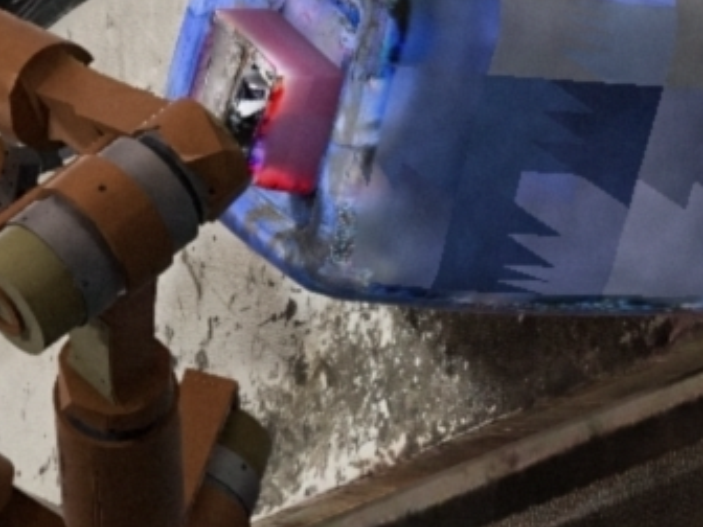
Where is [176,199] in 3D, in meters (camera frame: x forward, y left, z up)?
(2.495, 0.086, 0.031)

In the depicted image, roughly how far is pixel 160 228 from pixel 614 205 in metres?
0.843

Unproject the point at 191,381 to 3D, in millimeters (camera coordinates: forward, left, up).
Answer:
(2876, 91, -67)

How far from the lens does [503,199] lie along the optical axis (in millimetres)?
3241

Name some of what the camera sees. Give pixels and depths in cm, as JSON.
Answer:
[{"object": "blue plastic container", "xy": [473, 93], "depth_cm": 319.6}]

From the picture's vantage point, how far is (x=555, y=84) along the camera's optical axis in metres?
3.225

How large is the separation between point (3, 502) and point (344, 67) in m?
0.590

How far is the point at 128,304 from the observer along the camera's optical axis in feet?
8.308

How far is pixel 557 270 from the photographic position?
3287mm

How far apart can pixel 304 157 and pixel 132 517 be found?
22.69 inches

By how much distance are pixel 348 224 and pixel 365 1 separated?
14.3 centimetres

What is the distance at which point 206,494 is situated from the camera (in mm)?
2853

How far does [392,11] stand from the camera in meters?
3.158

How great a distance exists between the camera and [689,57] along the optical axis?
128.69 inches

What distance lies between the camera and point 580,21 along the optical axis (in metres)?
3.220
